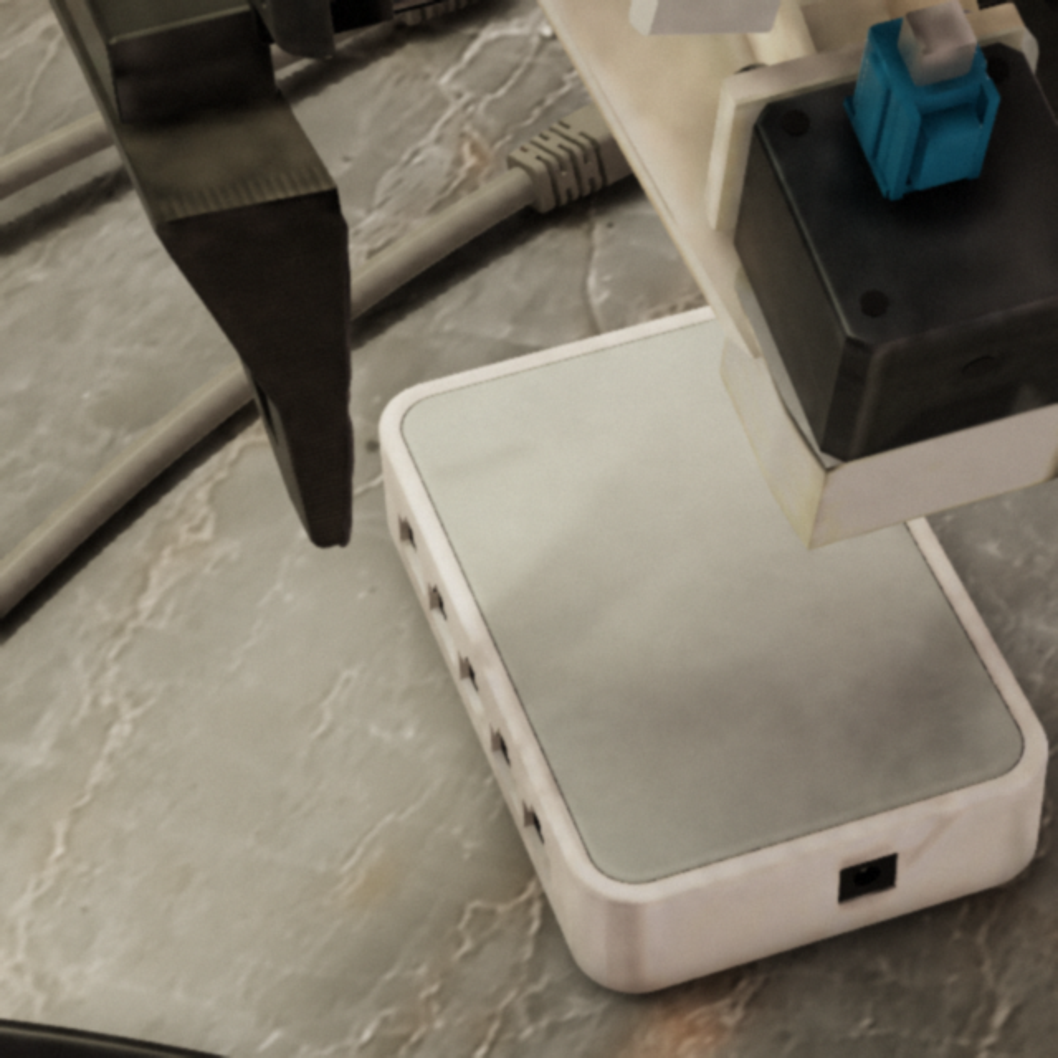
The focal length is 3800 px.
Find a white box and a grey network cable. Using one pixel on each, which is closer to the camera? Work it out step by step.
White box: pixel (685, 752), depth ≈ 52.3 cm
Grey network cable: pixel (567, 172), depth ≈ 62.1 cm
Compare the depths: 52.3 < 62.1
Closer: white box
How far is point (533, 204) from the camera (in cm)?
62.4
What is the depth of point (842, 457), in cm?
39.6
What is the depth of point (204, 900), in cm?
53.6
